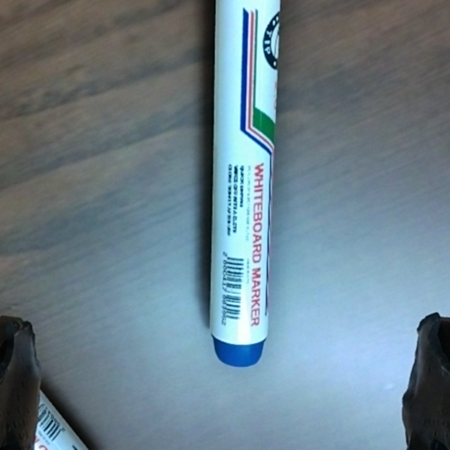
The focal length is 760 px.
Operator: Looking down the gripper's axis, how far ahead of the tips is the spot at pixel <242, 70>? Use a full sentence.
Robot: Looking down the gripper's axis, the fingertips are behind the spot at pixel <242, 70> by 9.6 cm.
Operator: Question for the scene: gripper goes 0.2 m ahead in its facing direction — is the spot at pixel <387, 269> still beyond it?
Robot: No
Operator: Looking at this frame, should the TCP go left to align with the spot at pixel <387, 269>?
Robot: No
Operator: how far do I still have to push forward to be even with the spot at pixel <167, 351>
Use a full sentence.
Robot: In the pointing direction, the distance still to close between the jaws and the spot at pixel <167, 351> is 9.0 cm.
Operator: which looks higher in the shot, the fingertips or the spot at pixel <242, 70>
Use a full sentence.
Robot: In the shot, the spot at pixel <242, 70> appears higher than the fingertips.
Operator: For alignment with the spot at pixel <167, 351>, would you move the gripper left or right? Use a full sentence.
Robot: The spot at pixel <167, 351> is positioned to the gripper's left.
